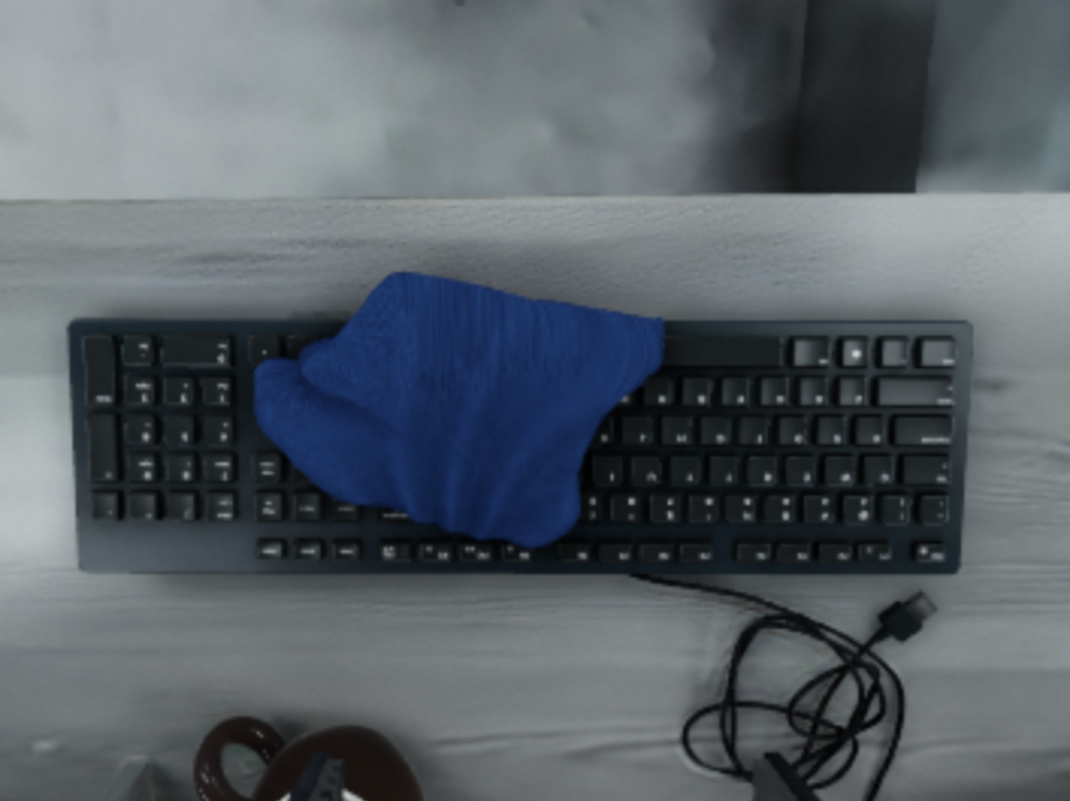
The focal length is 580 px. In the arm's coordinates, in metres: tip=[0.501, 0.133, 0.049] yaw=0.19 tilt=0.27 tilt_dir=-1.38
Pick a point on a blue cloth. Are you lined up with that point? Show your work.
Blue cloth: at (497, 430)
Where the gripper would land: (518, 495)
Error right in the picture ≈ -0.009 m
Error up in the picture ≈ 0.030 m
Picture right, in the arm's axes = (cos(yaw), sin(yaw)) = (cos(0.19), sin(0.19)) = (0.982, 0.189)
Picture up, in the arm's axes = (-sin(yaw), cos(yaw)) = (-0.189, 0.982)
Move = error right * picture right + error up * picture up = -0.009 * (0.982, 0.189) + 0.030 * (-0.189, 0.982) = (-0.015, 0.028) m
New position = tip + move = (0.501, 0.133) + (-0.015, 0.028) = (0.486, 0.161) m
Distance to move = sqrt((-0.015)^2 + 0.028^2) = 0.032 m
Lined up (within 0.02 m)? 0.032 >= 0.02, so no
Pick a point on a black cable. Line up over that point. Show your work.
Black cable: at (914, 615)
Where the gripper would land: (518, 495)
Error right in the picture ≈ 0.223 m
Error up in the picture ≈ -0.088 m
Picture right, in the arm's axes = (cos(yaw), sin(yaw)) = (cos(0.19), sin(0.19)) = (0.982, 0.189)
Picture up, in the arm's axes = (-sin(yaw), cos(yaw)) = (-0.189, 0.982)
Move = error right * picture right + error up * picture up = 0.223 * (0.982, 0.189) + (-0.088) * (-0.189, 0.982) = (0.236, -0.044) m
New position = tip + move = (0.501, 0.133) + (0.236, -0.044) = (0.737, 0.089) m
Distance to move = sqrt(0.236^2 + (-0.044)^2) = 0.240 m
Lined up before moving (within 0.02 m)? 0.240 >= 0.02, so no
